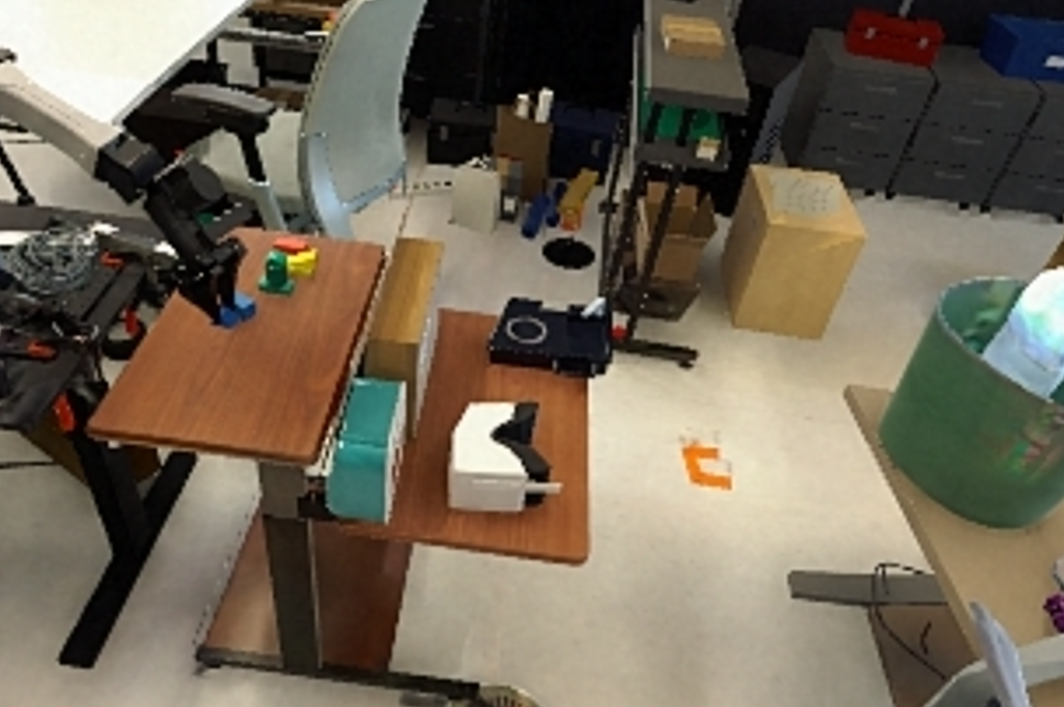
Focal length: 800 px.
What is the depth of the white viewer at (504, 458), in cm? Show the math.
True size ≈ 18.1 cm
Edges: (504, 402), (504, 511)
Size in pixels = 511 - 402 = 109 px
Depth = focal length × true size / size in pixels = 800 × 18.1 / 109 = 132.8 cm
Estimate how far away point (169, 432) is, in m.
1.187
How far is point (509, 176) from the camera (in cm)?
306.8
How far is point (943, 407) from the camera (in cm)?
136.9
